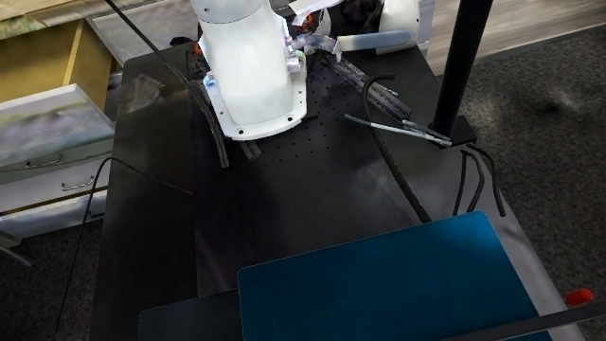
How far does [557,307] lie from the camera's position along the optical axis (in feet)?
1.361

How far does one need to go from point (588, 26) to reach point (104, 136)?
1.986 m

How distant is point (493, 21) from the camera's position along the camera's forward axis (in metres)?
1.739

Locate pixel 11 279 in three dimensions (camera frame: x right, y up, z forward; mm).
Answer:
(-1148, -431, 1426)

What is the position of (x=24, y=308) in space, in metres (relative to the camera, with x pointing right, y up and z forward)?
(-1.042, -0.515, 1.352)

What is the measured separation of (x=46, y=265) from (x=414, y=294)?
161.2 centimetres

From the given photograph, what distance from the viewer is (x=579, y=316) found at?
9.70 inches

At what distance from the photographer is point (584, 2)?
1.705 meters

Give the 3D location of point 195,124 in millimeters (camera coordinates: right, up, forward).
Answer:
(-192, 82, 645)

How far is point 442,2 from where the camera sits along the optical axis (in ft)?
6.150

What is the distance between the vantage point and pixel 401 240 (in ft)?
1.046

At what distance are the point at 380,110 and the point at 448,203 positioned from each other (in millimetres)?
195

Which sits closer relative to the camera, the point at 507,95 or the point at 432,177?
the point at 432,177

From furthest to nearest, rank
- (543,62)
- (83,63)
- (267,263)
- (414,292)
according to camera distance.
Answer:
(543,62)
(83,63)
(267,263)
(414,292)

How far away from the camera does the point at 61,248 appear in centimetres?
146.5

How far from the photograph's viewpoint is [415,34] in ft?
2.044

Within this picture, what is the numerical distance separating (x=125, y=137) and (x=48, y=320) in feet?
3.466

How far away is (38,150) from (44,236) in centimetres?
96.0

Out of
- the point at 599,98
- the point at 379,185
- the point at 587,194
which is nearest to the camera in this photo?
the point at 379,185

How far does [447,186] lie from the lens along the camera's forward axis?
1.694ft

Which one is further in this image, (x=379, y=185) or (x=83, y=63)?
(x=83, y=63)

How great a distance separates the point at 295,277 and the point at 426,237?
0.392ft

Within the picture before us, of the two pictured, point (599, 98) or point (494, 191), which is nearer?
point (494, 191)
